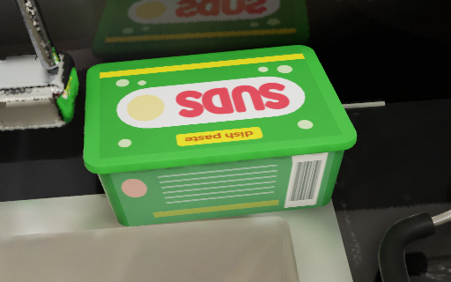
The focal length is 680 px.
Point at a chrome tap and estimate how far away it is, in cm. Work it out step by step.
Pixel: (33, 85)
Edge pixels: (39, 5), (39, 128)
Span in the image = 128 - 5 = 123 px
Physical span ≈ 6.7 cm
Depth = focal length × physical span / span in the image = 680 × 6.7 / 123 = 37.0 cm
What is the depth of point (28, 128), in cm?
37.8
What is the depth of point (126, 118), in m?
0.380
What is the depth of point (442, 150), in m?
0.427
